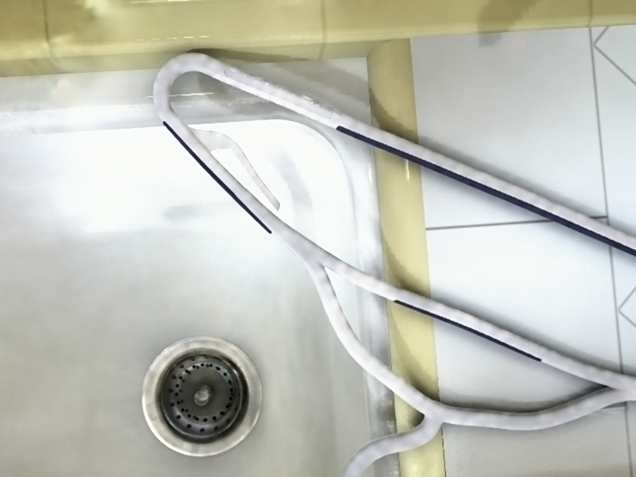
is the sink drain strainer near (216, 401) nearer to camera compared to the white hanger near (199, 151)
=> Nope
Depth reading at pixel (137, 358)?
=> Approx. 40.7cm
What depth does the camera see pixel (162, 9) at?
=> Approx. 24.6cm
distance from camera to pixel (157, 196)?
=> Approx. 39.6cm
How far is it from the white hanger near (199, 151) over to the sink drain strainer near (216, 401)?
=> Approx. 28.7cm
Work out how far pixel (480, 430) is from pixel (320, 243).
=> Approx. 19.2cm
